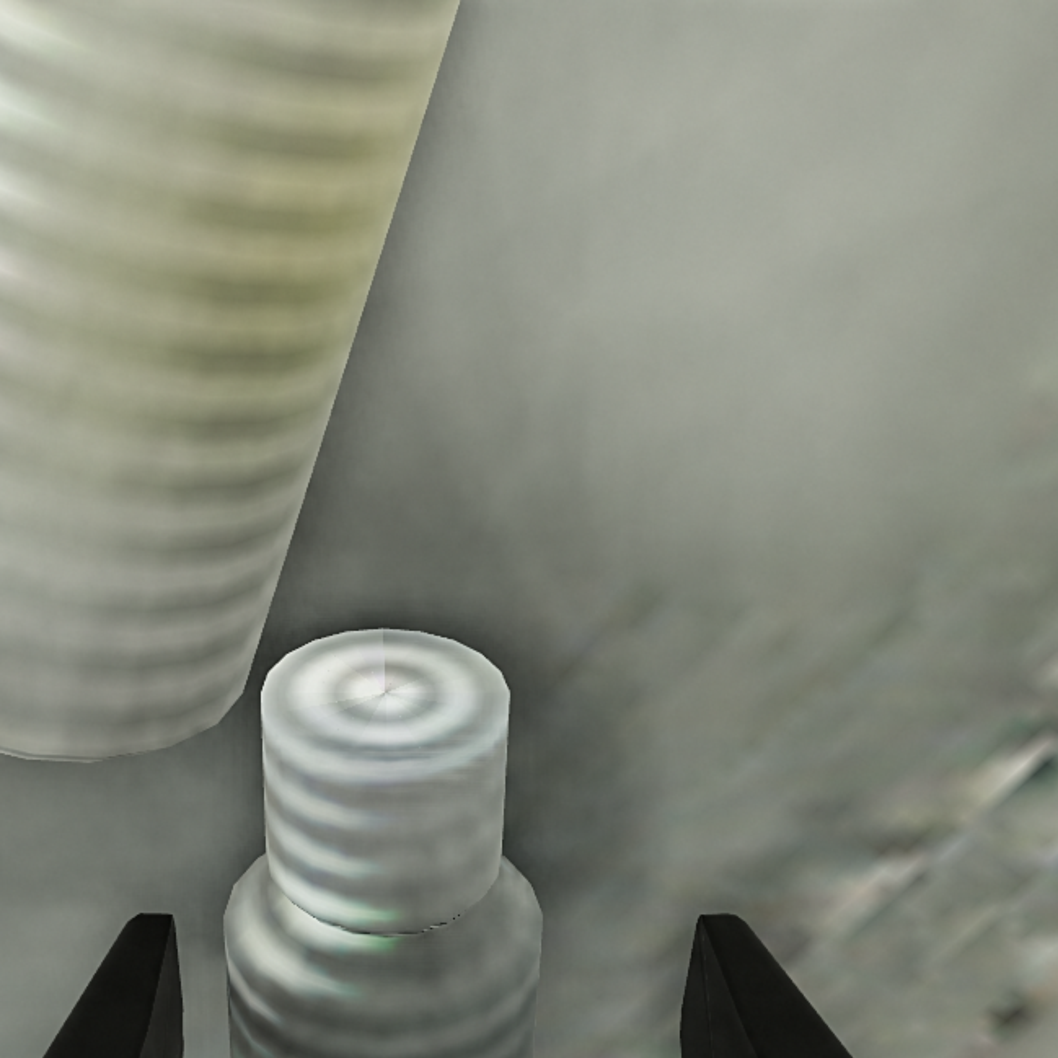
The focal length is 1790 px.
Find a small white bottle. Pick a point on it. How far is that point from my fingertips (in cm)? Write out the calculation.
Where the fingertips would meet: pixel (433, 962), depth ≈ 14.0 cm
Small white bottle: pixel (354, 954), depth ≈ 12.6 cm
Ahead = object depth - fingertip depth = 12.6 - 14.0 = -1.4 cm
Right of the fingertips ≈ -0.6 cm
Down from the fingertips ≈ -0.3 cm
Distance = sqrt(ahead^2 + right^2 + down^2) = sqrt((-1.4)^2 + (-0.6)^2 + (-0.3)^2) = 1.6 cm
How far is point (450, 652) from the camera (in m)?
0.13
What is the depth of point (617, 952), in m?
0.15
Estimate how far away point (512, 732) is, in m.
0.14
